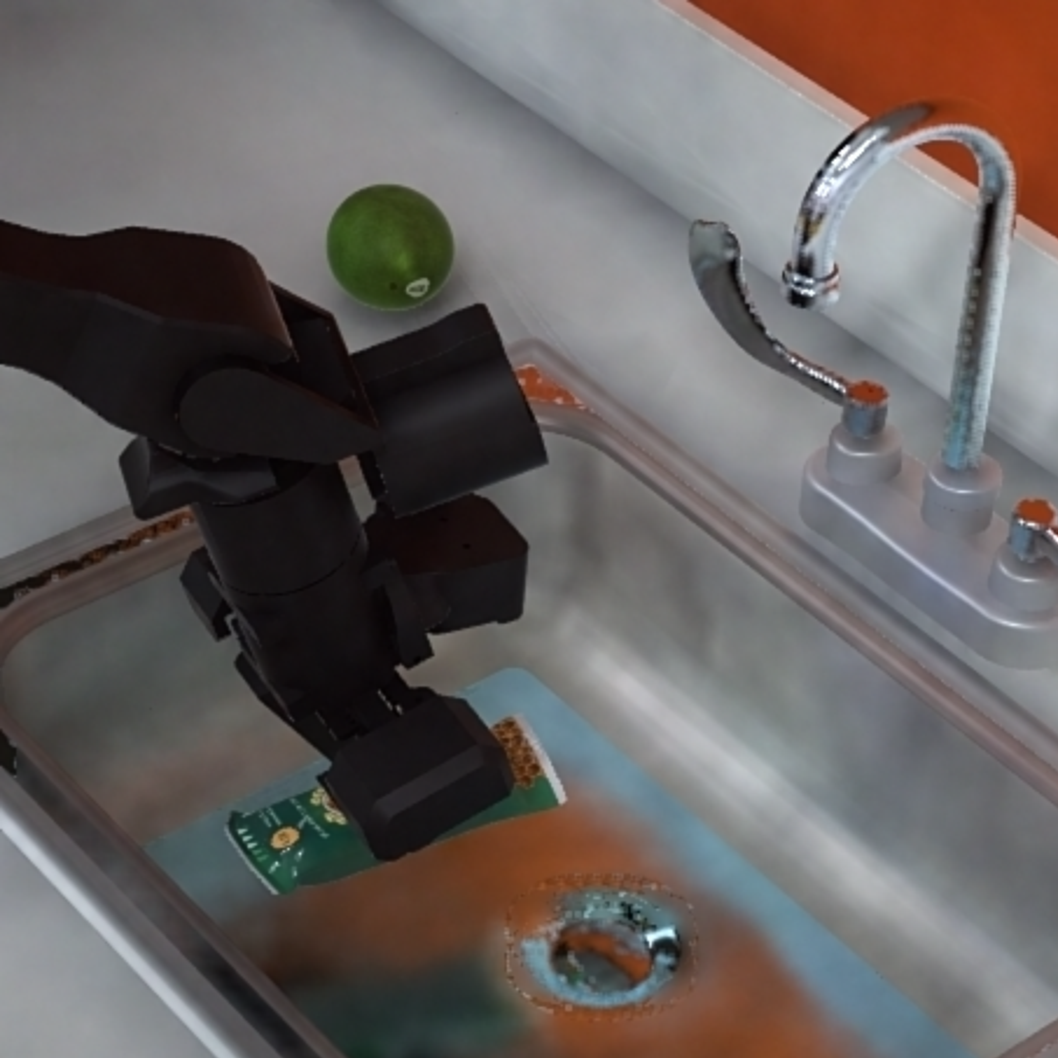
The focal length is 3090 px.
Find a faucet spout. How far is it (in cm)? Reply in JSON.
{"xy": [905, 127], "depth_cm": 114.7}
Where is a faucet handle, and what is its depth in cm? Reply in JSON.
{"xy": [725, 248], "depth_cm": 132.4}
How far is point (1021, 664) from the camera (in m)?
1.282
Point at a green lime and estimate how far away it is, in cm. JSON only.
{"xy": [384, 239], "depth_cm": 140.7}
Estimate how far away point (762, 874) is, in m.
1.349
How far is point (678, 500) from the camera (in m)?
1.362
